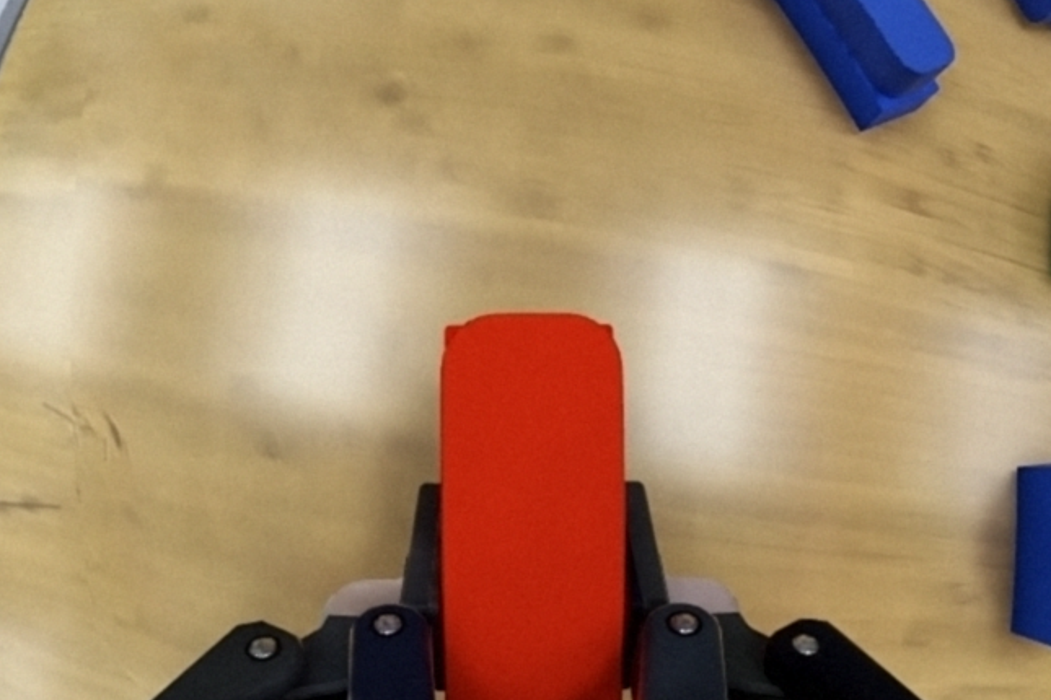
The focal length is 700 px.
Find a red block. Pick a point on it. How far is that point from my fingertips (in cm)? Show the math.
Where the fingertips would meet: at (528, 526), depth ≈ 14.4 cm
Red block: at (514, 640), depth ≈ 10.3 cm
Ahead = object depth − fingertip depth = 10.3 − 14.4 = -4.1 cm
Right of the fingertips ≈ -0.3 cm
Down from the fingertips ≈ 1.0 cm
Total distance = √(ahead² + right² + down²) = √((-4.1)² + (-0.3)² + 1.0²) = 4.2 cm
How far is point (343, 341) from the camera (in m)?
0.216
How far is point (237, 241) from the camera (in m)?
0.219
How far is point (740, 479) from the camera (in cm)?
21.1
